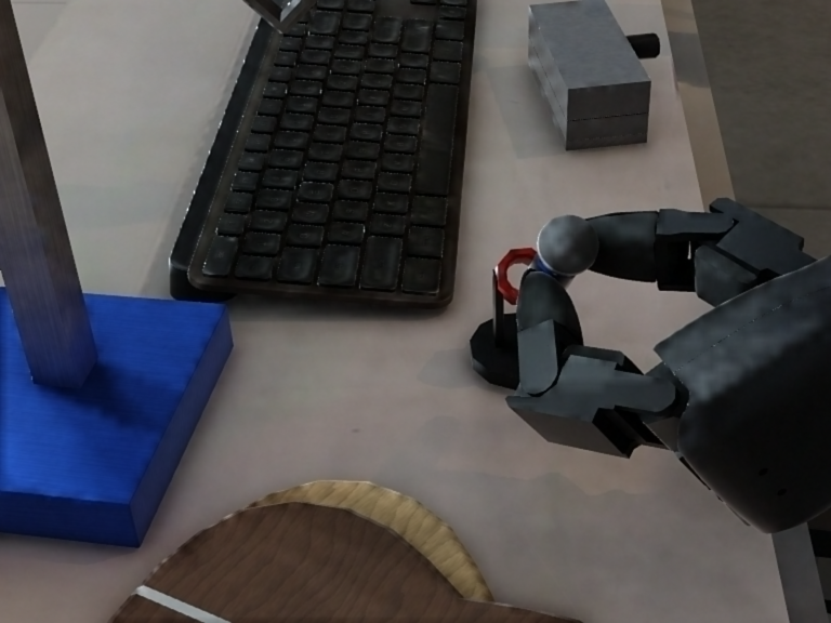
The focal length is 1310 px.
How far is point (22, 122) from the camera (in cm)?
45.6
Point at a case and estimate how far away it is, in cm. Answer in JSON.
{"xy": [582, 105], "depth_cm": 68.0}
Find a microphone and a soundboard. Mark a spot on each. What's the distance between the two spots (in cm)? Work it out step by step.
Microphone: pixel (563, 246), depth ≈ 43.6 cm
Soundboard: pixel (466, 581), depth ≈ 46.0 cm
Gap in the image plane ≈ 12.0 cm
Depth gap = 46.0 - 43.6 = 2.4 cm
Distance = sqrt(gap in the image plane^2 + depth gap^2) = sqrt(12.0^2 + 2.4^2) = 12.2 cm
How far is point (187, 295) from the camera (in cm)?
60.2
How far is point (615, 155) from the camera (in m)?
0.691
